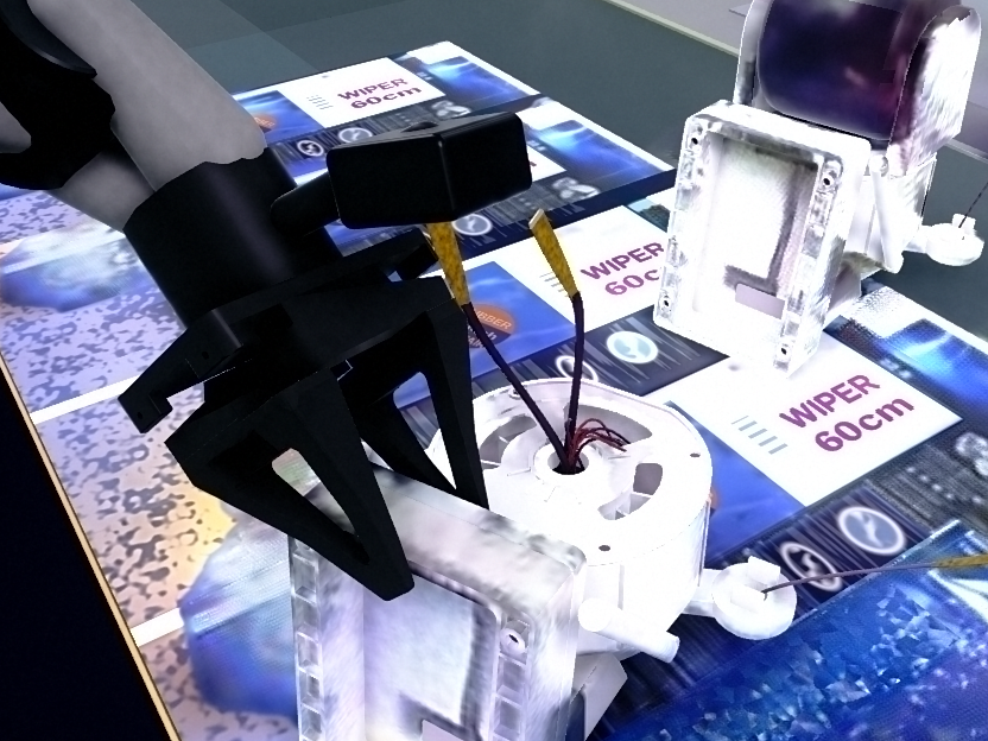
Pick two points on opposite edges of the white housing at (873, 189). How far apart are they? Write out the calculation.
Real size ≈ 20.0 cm
Endpoints: (720, 99), (980, 253)
Apparent size = √((980 - 720)² + (253 - 99)²) = 302 px
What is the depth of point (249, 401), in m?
0.308
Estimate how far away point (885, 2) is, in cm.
57.6
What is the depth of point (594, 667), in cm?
42.1
